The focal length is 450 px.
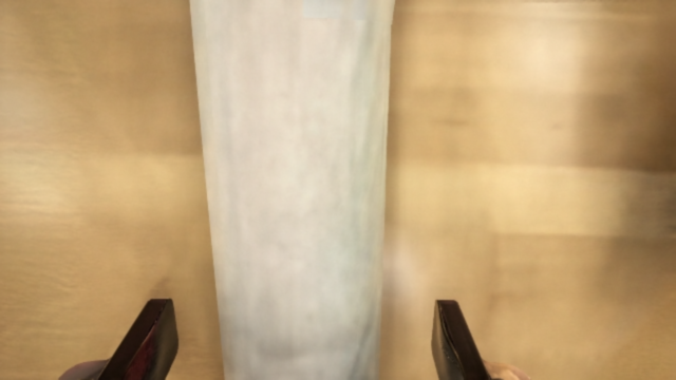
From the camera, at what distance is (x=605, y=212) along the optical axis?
17.0 centimetres

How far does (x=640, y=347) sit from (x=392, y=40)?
0.16 meters

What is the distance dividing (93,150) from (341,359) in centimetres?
11.5

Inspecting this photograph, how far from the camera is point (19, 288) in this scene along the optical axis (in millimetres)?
182

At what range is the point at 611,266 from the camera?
0.18 metres

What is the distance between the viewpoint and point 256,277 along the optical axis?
0.403 feet

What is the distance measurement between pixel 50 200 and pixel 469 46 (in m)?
0.16

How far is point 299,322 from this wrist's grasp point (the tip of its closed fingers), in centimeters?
4.0

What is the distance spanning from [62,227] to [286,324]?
0.11 meters

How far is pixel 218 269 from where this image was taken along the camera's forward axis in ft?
0.44

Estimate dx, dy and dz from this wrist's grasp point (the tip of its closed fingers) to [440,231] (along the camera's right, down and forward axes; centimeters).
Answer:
(5.1, -2.3, 0.9)

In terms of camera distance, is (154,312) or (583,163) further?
(583,163)

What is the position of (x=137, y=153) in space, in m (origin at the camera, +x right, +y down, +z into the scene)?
(-0.073, -0.013, 0.165)

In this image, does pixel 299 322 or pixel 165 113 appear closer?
pixel 299 322

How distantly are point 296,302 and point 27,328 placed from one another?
0.450 feet

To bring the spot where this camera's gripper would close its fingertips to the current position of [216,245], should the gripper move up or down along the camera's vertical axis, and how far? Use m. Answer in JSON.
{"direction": "up", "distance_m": 0.023}

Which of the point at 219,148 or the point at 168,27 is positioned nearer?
the point at 219,148

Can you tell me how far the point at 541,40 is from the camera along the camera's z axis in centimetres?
15.2

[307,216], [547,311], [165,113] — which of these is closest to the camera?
[307,216]

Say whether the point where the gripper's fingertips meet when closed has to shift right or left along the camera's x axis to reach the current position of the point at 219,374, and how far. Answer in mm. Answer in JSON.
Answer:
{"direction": "left", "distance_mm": 39}

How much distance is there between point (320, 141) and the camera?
0.360 feet

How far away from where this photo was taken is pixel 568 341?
7.34 inches

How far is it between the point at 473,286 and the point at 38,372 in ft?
0.61

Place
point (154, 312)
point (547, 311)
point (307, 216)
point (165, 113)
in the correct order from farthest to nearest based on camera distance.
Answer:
point (547, 311)
point (165, 113)
point (154, 312)
point (307, 216)

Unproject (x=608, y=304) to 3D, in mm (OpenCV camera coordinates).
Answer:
(108, 46, 181)

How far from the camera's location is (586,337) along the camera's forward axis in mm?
186

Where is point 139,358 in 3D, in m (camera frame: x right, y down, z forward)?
(-0.054, 0.046, 0.123)
